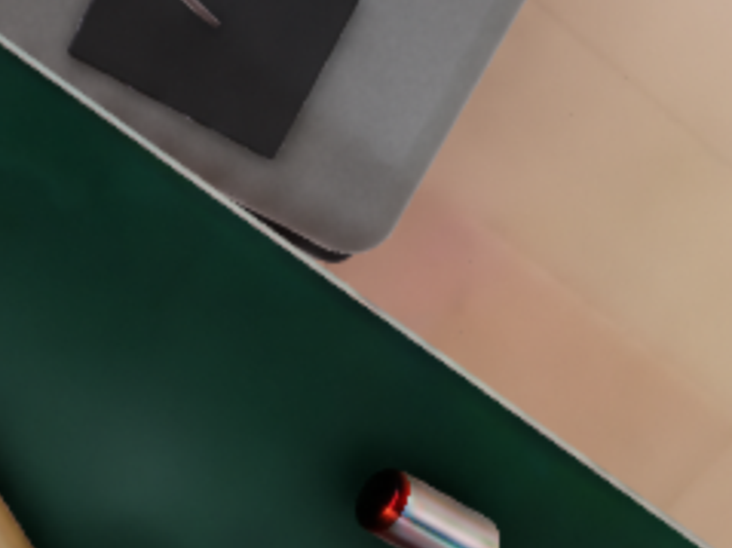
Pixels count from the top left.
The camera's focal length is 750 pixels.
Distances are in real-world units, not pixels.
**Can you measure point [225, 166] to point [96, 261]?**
570 mm

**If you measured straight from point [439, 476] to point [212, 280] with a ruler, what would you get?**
50 mm

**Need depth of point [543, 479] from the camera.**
141 mm

